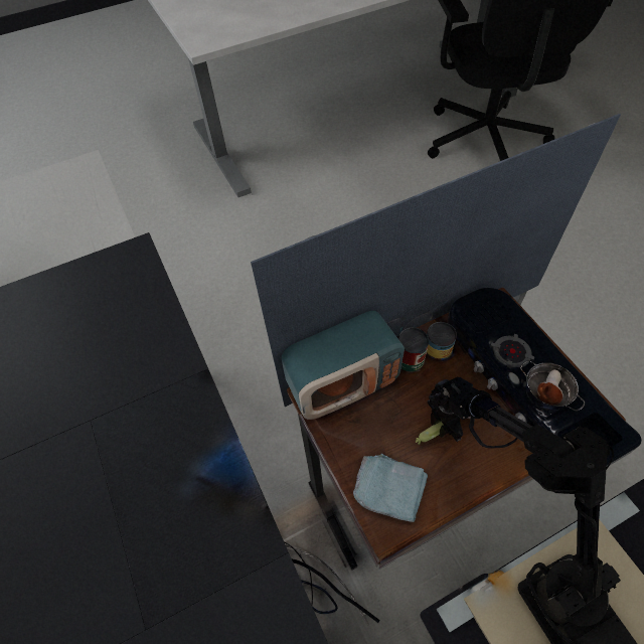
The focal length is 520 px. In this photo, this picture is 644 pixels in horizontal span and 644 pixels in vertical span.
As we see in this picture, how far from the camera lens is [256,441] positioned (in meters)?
1.807

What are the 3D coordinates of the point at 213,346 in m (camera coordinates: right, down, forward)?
(-0.423, 0.096, 2.036)

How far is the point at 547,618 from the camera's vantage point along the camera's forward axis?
80.4 cm

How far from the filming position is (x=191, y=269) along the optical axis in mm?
2268

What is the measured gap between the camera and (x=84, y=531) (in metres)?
0.951

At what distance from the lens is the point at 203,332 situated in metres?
2.075

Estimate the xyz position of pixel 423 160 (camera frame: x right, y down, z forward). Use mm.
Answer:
(508, -811, 2614)

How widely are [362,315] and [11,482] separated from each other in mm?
762

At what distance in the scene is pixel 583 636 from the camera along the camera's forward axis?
2.685 ft

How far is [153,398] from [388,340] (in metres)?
0.509

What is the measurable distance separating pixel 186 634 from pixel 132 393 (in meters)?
0.477

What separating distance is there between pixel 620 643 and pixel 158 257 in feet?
4.007

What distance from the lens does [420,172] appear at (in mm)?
2563

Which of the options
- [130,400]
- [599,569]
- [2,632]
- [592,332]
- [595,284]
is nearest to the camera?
[599,569]

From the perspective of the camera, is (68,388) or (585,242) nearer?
(68,388)

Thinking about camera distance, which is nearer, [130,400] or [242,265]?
[130,400]

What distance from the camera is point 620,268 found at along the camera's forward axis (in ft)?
7.128

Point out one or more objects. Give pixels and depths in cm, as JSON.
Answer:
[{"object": "metal pot", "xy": [573, 389], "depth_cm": 105.2}, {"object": "mushroom", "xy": [549, 393], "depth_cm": 101.9}, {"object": "teal toy microwave", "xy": [335, 364], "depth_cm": 101.0}, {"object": "light blue folded towel", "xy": [401, 486], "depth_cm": 100.7}]
